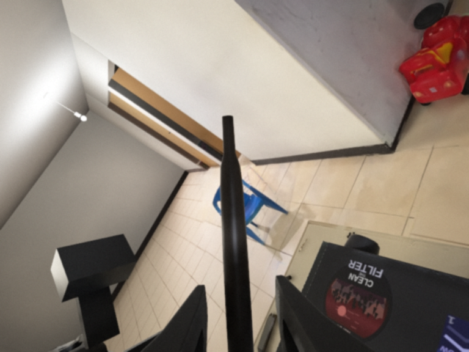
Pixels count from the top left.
With respect to the gripper tips, the lateral displacement of the surface at (323, 282) is 0.104 m to the right.
Relative to the gripper, the surface at (96, 304) is on the left.
The gap between the jaw tips and the surface at (239, 172) is about 0.047 m.
In this camera frame, the fingers aim at the surface at (96, 304) once they move down.
